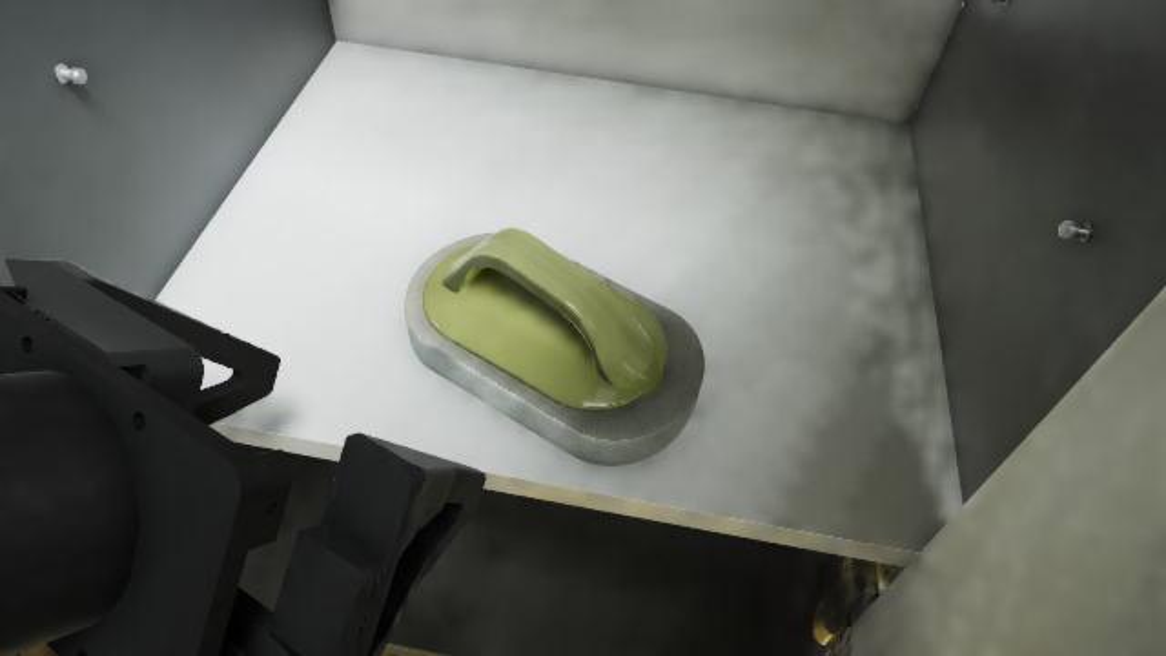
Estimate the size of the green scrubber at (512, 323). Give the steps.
Physical size ~ 13.9 cm
Endpoints: (416, 271), (688, 419)
Size in pixels = sqrt((688 - 416)**2 + (419 - 271)**2) = 310 px
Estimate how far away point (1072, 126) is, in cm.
29.0
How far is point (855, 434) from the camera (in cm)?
34.3
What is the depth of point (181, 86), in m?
0.37
